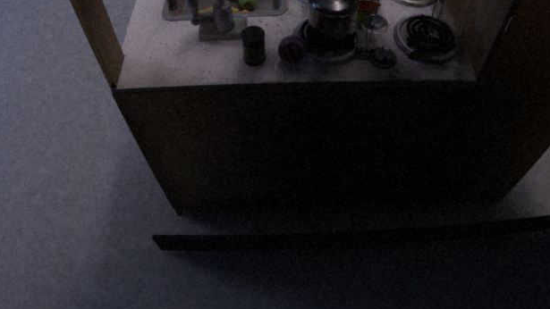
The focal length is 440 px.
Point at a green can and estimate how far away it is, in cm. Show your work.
Position in the image: (258, 44)
Opposite edges: (252, 25), (255, 66)
Size in the image = √((255 - 252)² + (66 - 25)²) = 41 px
Physical size ≈ 7.4 cm
Depth = focal length × physical size / size in the image = 440 × 7.4 / 41 = 79.4 cm
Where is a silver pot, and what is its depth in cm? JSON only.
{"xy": [336, 31], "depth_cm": 77.7}
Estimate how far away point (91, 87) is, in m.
1.562
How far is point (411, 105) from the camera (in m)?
0.835
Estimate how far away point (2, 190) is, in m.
1.326
